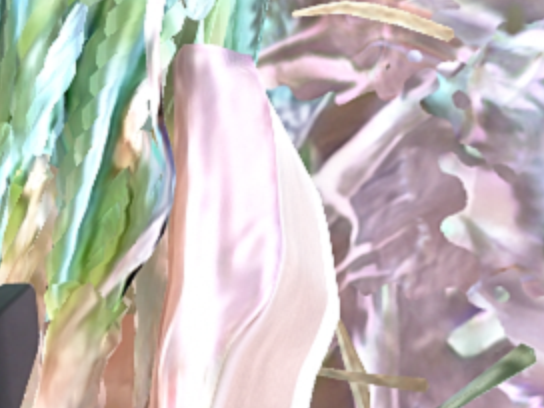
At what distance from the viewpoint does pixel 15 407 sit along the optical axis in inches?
4.13

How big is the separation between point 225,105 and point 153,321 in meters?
0.080

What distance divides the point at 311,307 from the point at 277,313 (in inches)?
2.06

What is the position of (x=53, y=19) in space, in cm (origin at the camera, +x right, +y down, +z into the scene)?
(-7.6, -6.4, 25.2)

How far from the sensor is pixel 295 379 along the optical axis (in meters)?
0.324

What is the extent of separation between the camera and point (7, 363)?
0.101 meters

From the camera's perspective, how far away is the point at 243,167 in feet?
0.767

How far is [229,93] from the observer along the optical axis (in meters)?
0.240

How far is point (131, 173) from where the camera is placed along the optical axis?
24.3 cm

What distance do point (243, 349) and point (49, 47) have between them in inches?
4.70

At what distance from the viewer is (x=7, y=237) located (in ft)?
0.836

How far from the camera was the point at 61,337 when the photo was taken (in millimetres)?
242

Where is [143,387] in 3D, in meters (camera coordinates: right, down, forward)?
(-0.044, 0.060, 0.261)

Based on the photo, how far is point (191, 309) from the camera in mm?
221

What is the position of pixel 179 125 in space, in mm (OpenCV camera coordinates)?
(-31, -26, 243)
